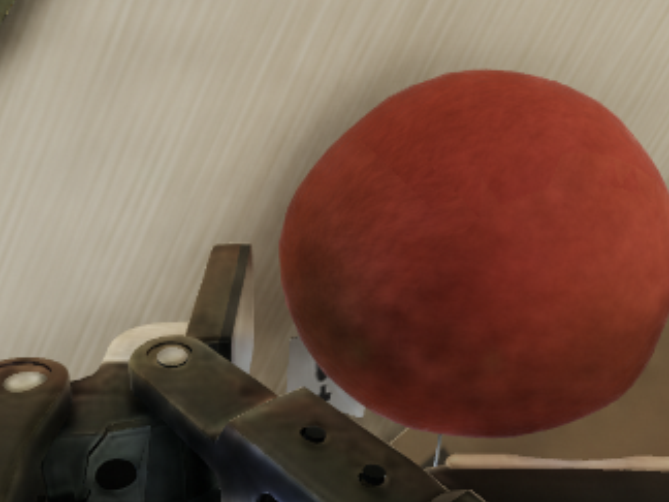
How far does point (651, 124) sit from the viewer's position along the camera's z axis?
0.214m

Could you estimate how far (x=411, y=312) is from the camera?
0.465 ft

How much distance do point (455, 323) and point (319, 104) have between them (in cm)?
6.6

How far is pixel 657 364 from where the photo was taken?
20.2 cm

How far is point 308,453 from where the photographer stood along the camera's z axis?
88mm

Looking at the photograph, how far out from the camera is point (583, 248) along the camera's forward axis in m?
0.136

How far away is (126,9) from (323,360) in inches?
3.13

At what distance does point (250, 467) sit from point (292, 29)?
0.350 feet

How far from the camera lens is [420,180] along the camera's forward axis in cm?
14.2

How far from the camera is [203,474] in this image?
4.54 inches

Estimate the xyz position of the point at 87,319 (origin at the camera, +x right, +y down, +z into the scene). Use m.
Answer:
(-0.057, 0.015, 0.191)

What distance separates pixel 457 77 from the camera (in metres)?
0.155

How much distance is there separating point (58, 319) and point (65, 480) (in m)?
0.087

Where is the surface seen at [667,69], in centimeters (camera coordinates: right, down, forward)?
(8.4, -4.6, 20.7)

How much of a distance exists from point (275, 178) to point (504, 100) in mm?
62

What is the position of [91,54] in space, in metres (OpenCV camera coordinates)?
(-0.049, -0.039, 0.161)

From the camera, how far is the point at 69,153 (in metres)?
0.170
